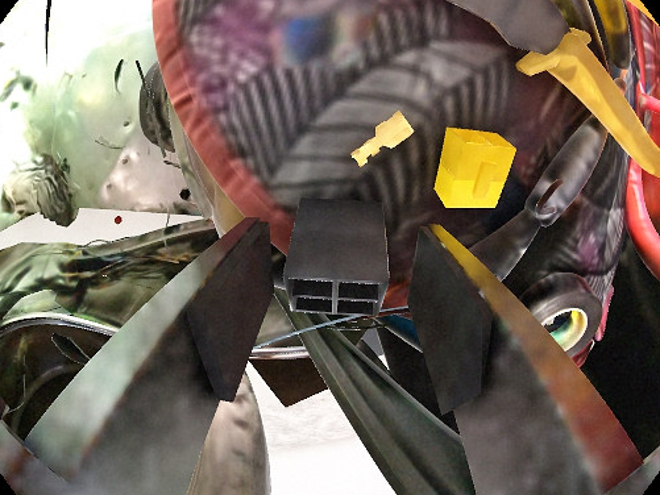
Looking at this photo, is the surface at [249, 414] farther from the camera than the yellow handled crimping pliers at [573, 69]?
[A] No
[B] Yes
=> B
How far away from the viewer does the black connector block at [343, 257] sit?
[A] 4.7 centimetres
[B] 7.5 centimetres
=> B
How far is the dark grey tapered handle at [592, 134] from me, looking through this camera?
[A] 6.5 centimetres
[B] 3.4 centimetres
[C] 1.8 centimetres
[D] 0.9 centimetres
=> A
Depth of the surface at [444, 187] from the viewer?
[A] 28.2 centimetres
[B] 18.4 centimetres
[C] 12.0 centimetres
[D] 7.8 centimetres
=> D
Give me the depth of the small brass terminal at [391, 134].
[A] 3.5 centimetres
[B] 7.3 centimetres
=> B
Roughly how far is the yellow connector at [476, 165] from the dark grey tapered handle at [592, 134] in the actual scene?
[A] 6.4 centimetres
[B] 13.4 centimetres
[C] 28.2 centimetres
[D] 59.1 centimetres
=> A
